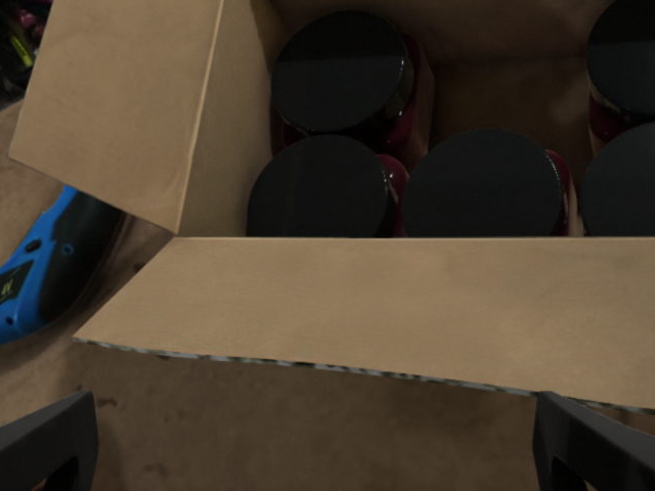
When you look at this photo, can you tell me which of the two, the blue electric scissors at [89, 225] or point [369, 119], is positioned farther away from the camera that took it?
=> the blue electric scissors at [89, 225]
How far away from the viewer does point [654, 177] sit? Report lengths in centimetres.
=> 44.9 centimetres
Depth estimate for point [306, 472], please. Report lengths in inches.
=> 20.8 inches
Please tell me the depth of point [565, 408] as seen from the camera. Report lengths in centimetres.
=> 16.5 centimetres
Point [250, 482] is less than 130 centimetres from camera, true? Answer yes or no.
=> yes
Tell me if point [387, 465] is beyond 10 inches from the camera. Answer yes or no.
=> yes
